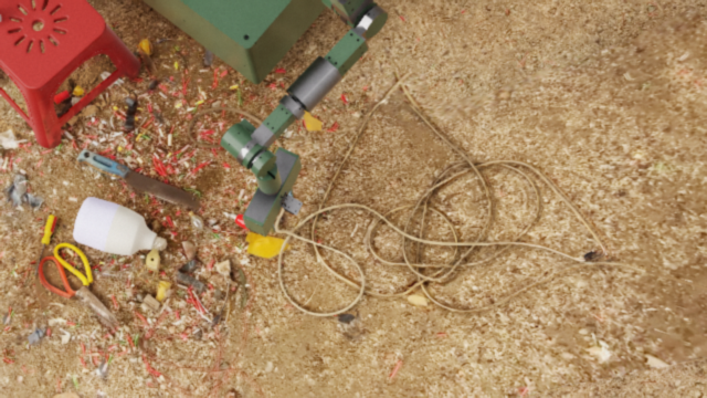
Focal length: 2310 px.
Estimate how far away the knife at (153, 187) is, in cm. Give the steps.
Real size ~ 26.4 cm
Endpoints: (78, 155), (199, 207)
Size in pixels = sqrt((199 - 78)**2 + (207 - 155)**2) = 132 px
Depth = focal length * real size / size in pixels = 2310 * 26.4 / 132 = 462.0 cm
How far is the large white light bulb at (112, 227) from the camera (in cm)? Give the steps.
Real size ~ 18.2 cm
Endpoints: (77, 216), (166, 246)
Size in pixels = sqrt((166 - 77)**2 + (246 - 216)**2) = 94 px
Depth = focal length * real size / size in pixels = 2310 * 18.2 / 94 = 447.3 cm
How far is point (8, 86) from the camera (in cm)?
464.5
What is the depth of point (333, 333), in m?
4.447
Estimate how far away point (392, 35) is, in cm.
462.7
